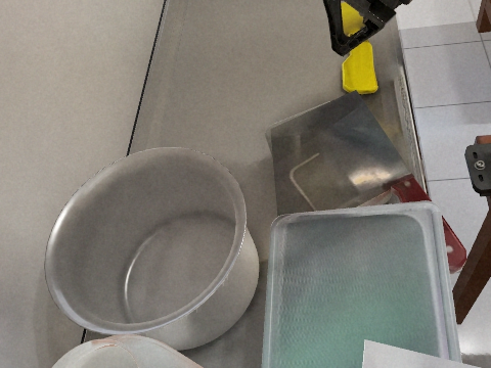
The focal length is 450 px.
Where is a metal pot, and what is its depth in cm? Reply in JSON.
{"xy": [162, 249], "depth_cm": 54.2}
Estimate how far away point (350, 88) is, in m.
0.63
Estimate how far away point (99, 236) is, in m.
0.48
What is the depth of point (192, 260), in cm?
52.9
